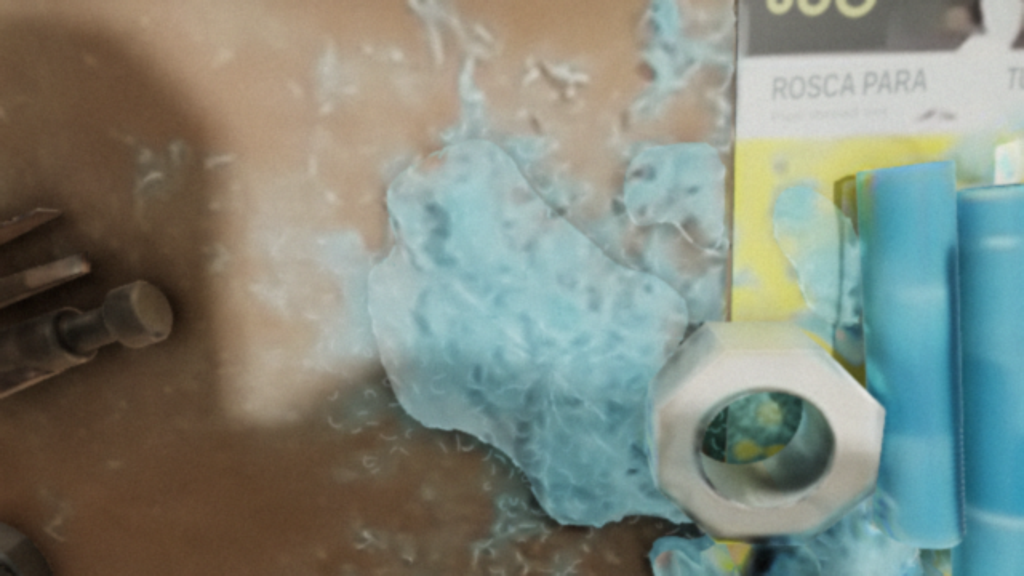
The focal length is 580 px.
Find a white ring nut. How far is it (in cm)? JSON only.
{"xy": [836, 472], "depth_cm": 15.1}
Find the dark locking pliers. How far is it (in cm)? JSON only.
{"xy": [61, 336], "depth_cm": 16.3}
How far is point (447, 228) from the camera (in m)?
0.16
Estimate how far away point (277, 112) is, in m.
0.16
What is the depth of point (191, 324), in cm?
17.9
